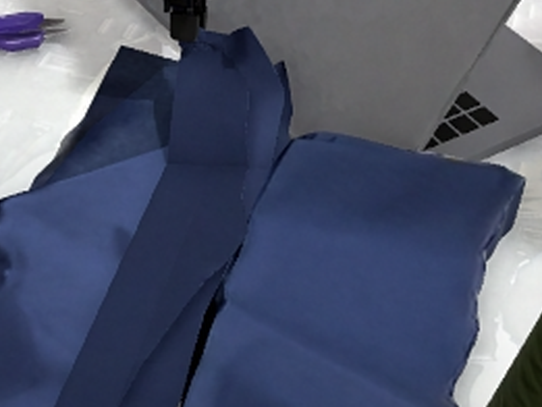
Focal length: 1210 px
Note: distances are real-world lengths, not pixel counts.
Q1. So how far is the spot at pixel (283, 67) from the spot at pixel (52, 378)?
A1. 10.6 inches.

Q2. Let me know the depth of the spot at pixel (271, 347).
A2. 25.8 inches.

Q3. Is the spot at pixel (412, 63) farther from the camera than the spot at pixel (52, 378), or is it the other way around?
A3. The spot at pixel (412, 63).

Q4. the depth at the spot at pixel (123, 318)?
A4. 26.7 inches.

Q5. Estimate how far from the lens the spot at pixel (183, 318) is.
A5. 26.7 inches.

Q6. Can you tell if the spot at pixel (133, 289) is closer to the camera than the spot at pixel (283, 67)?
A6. Yes.

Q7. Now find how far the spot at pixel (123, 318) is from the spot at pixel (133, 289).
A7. 0.9 inches.

